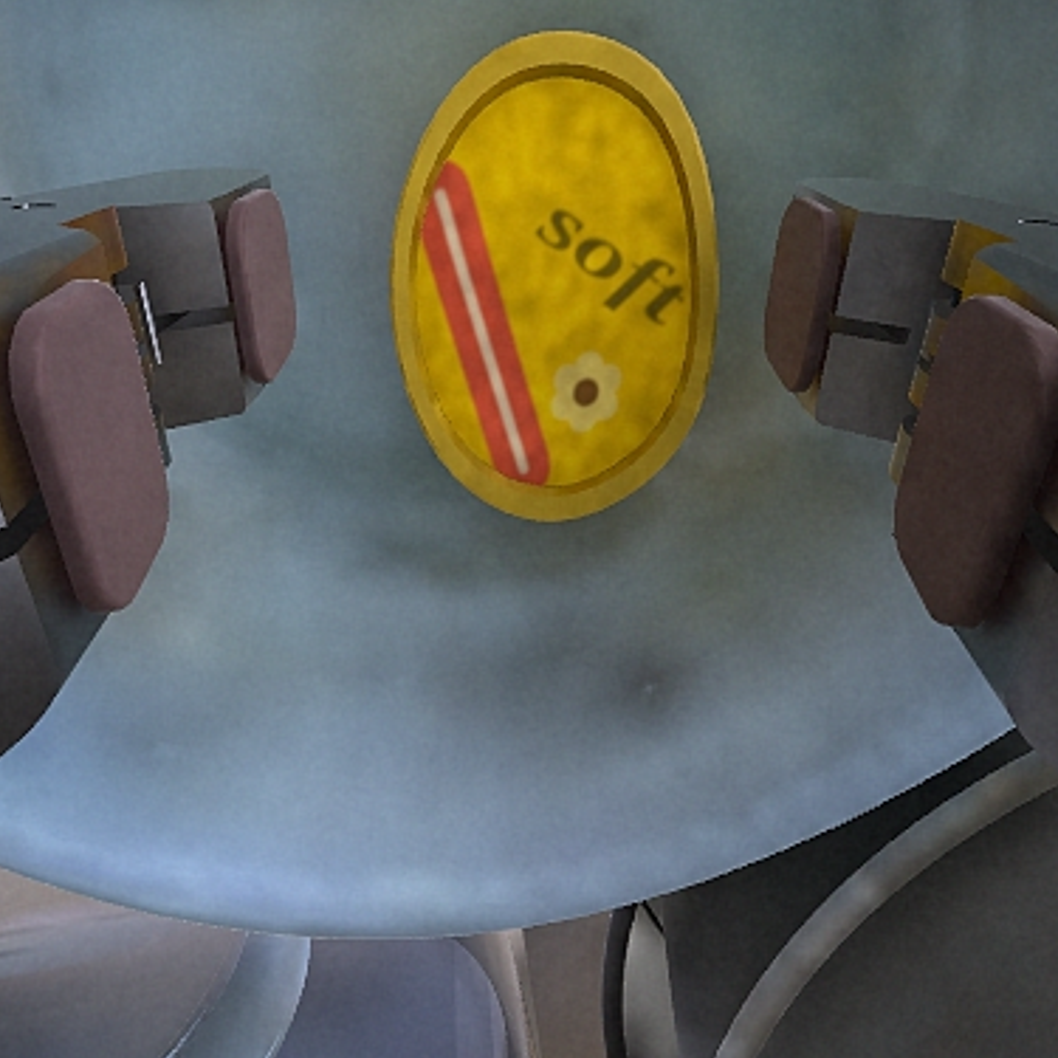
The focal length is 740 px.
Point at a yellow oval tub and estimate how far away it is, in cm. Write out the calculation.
Pixel: (526, 376)
Edge pixels: (554, 31), (554, 521)
Apparent size = 521 − 31 = 490 px
Actual size ≈ 9.9 cm
Depth = focal length × actual size ÷ apparent size = 740 × 9.9 ÷ 490 = 15.0 cm
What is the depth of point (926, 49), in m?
0.176
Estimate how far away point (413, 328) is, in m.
0.158
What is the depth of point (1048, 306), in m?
0.062
